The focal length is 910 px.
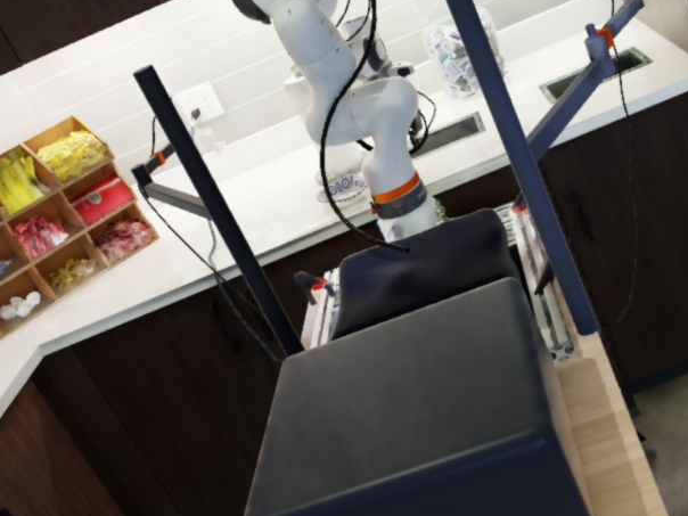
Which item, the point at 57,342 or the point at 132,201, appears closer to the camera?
the point at 57,342

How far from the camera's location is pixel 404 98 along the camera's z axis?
1.849 metres

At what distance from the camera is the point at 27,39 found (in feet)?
8.243

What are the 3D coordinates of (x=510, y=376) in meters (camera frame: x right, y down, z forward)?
(0.220, 0.156, 1.201)

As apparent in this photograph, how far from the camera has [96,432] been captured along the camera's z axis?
2.549m

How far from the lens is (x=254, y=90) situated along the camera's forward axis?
2.904 metres

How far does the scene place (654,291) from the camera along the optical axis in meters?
2.348

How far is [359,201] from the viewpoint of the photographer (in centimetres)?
231.1

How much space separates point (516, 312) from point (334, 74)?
69.6 cm

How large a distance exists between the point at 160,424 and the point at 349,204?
31.47 inches

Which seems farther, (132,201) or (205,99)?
(205,99)

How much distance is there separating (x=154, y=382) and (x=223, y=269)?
0.392 metres

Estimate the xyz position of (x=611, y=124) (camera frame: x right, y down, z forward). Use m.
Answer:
(0.648, -0.323, 2.156)

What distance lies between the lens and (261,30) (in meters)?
2.821

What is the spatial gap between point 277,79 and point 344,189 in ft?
2.135

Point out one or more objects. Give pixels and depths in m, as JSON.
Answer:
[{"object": "case", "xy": [411, 461], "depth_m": 1.139}]

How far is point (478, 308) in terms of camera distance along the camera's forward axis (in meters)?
1.393

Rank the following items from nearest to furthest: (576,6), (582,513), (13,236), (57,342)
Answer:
(582,513) → (57,342) → (13,236) → (576,6)
